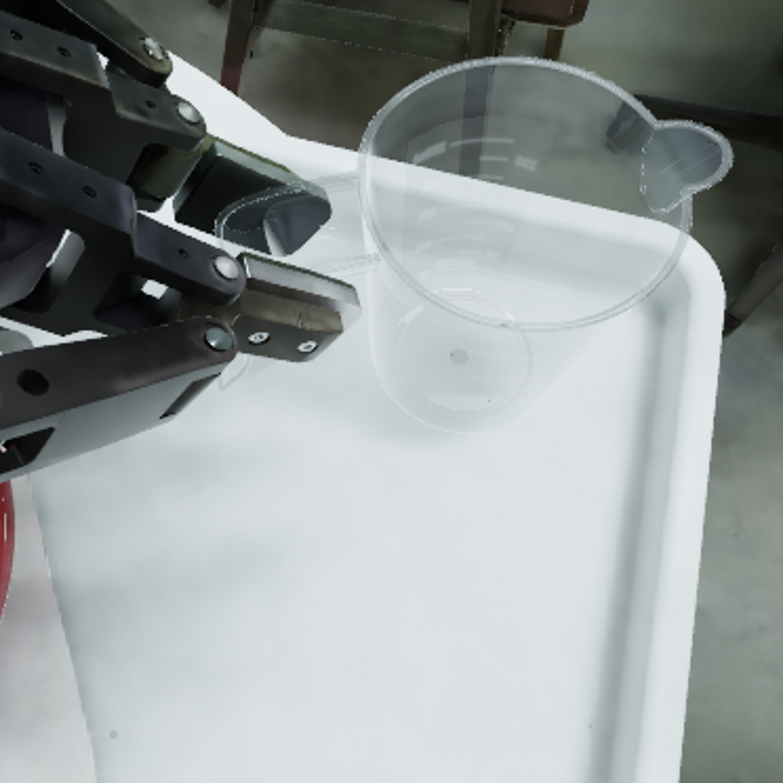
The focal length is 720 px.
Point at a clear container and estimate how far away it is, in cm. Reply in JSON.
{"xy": [455, 182], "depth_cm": 22.3}
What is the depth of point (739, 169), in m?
1.262
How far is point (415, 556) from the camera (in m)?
0.260
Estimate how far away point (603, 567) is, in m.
0.261
